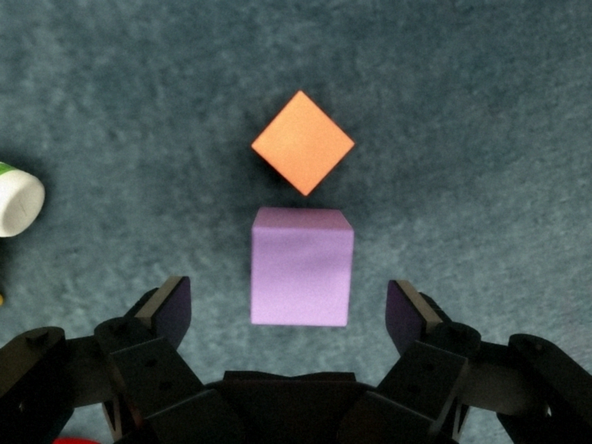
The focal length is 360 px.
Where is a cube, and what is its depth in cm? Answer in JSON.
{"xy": [303, 129], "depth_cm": 17.6}
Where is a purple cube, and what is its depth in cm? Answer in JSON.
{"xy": [299, 276], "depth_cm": 17.6}
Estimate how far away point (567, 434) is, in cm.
7.5
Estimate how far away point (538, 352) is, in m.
0.093
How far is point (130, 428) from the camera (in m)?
0.081
